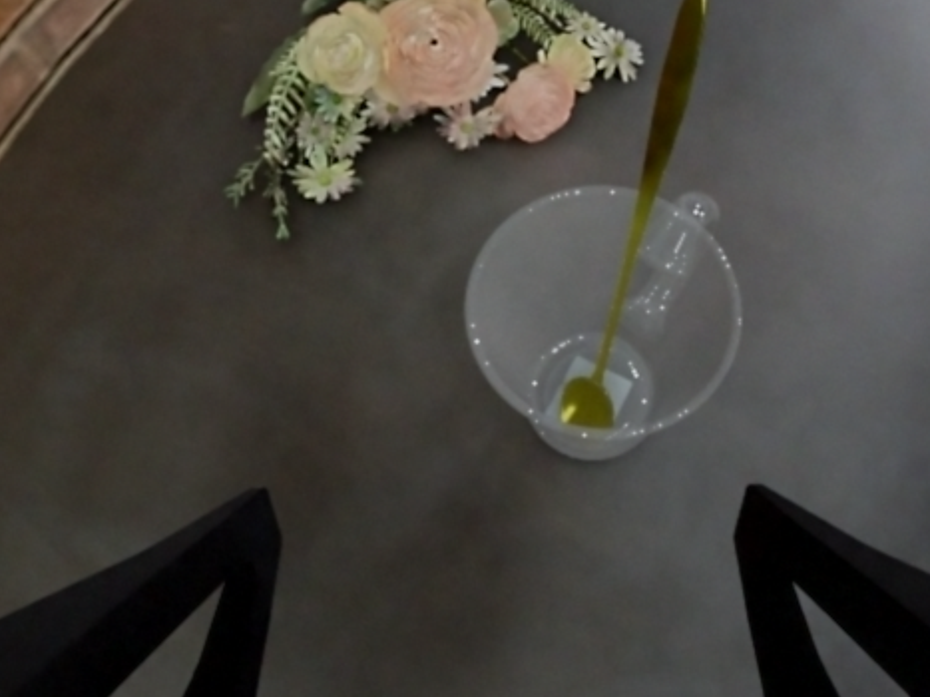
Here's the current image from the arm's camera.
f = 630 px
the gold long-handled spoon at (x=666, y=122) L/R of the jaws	right
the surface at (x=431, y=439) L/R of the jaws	left
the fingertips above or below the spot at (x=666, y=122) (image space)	below
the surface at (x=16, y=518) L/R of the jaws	left
